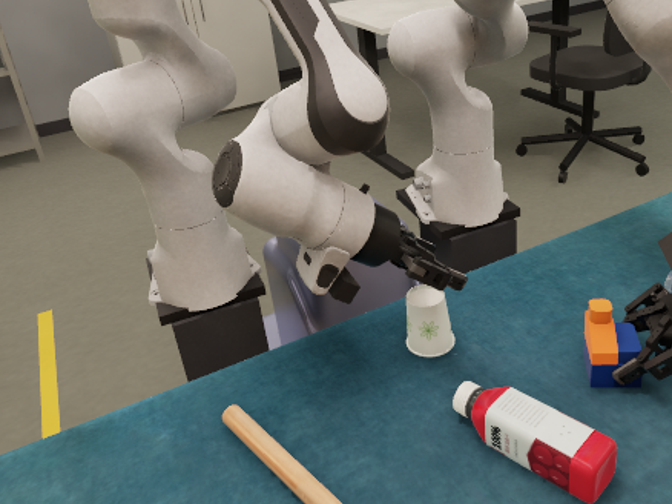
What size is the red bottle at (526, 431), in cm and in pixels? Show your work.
Physical size ≈ 18.0 cm
Opposite edges: (467, 399), (612, 477)
Size in pixels = √((612 - 467)² + (477 - 399)²) = 165 px
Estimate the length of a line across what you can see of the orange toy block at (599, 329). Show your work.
Physical size ≈ 8.1 cm
Opposite edges: (595, 299), (604, 364)
Size in pixels = √((604 - 595)² + (364 - 299)²) = 66 px
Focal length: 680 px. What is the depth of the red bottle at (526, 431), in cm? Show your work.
Depth = focal length · physical size / size in pixels = 680 · 18.0 / 165 = 74.2 cm
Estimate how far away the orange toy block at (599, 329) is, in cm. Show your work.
Depth = focal length · physical size / size in pixels = 680 · 8.1 / 66 = 83.5 cm
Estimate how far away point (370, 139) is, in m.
0.71
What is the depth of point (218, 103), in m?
1.02
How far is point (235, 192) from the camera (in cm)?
69.8
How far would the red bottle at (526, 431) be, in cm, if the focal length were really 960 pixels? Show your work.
Depth = focal length · physical size / size in pixels = 960 · 18.0 / 165 = 104.7 cm
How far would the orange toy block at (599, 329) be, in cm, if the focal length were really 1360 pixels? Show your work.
Depth = focal length · physical size / size in pixels = 1360 · 8.1 / 66 = 166.9 cm
